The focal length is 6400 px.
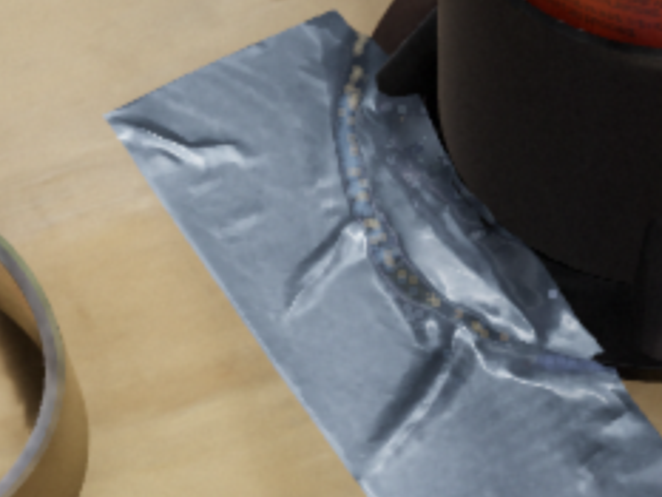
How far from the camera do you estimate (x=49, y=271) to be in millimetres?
1082

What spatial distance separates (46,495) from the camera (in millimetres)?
1036

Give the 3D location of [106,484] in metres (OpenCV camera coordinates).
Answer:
(-0.037, 0.039, 1.056)

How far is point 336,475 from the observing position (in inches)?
41.65

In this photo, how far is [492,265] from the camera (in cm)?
107.6

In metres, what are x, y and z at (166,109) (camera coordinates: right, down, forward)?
(-0.028, -0.024, 1.104)

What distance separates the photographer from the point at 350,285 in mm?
1081

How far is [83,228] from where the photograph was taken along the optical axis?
3.570 ft

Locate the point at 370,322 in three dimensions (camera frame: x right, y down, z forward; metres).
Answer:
(0.007, 0.012, 1.077)

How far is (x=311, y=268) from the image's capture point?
1.08m

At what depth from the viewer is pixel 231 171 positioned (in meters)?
1.10

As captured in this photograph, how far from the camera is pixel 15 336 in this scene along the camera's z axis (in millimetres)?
1074
